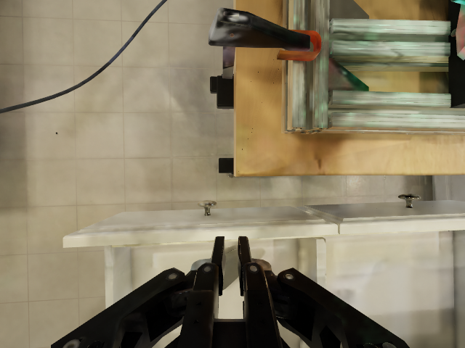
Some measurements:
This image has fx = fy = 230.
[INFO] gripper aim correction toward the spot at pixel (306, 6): Right by 7.5 centimetres, then up by 20.8 centimetres.
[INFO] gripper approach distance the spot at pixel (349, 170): 11.2 centimetres.
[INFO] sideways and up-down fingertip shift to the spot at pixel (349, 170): Right by 14.2 centimetres, then up by 3.8 centimetres.
